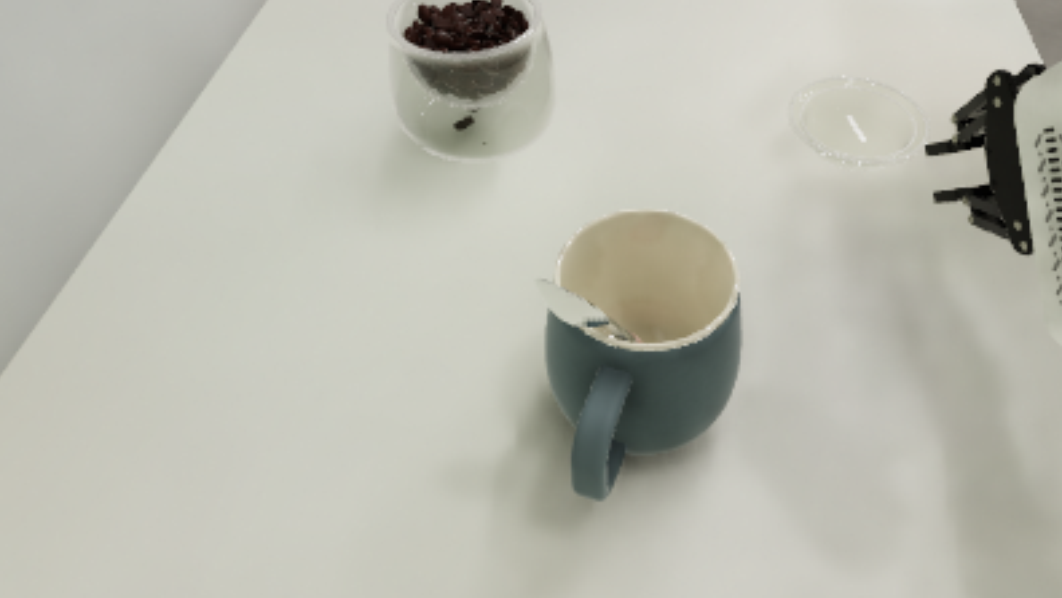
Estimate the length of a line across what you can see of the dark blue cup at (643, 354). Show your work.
Physical span ≈ 10.9 cm
Edges: (643, 209), (643, 455)
Apparent span = 455 − 209 = 246 px
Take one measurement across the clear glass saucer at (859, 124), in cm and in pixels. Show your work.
Physical span ≈ 9.1 cm
Edges: (791, 123), (929, 123)
Apparent span = 929 − 791 = 138 px
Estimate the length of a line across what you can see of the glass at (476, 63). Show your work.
Physical span ≈ 9.9 cm
Edges: (389, 86), (550, 45)
Apparent span = √((550 − 389)² + (86 − 45)²) = 166 px
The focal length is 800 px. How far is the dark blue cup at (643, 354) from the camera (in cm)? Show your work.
Depth = focal length × physical span ÷ apparent span = 800 × 10.9 ÷ 246 = 35.4 cm
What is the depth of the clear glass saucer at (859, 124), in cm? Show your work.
Depth = focal length × physical span ÷ apparent span = 800 × 9.1 ÷ 138 = 52.8 cm
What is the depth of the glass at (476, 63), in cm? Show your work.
Depth = focal length × physical span ÷ apparent span = 800 × 9.9 ÷ 166 = 47.7 cm
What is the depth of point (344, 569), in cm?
33.8
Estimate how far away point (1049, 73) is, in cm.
24.1
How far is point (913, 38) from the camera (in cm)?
62.3
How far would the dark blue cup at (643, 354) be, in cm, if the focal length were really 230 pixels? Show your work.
Depth = focal length × physical span ÷ apparent span = 230 × 10.9 ÷ 246 = 10.2 cm
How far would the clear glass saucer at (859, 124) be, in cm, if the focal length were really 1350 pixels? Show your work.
Depth = focal length × physical span ÷ apparent span = 1350 × 9.1 ÷ 138 = 89.0 cm
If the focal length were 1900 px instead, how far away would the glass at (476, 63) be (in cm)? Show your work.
Depth = focal length × physical span ÷ apparent span = 1900 × 9.9 ÷ 166 = 113.3 cm
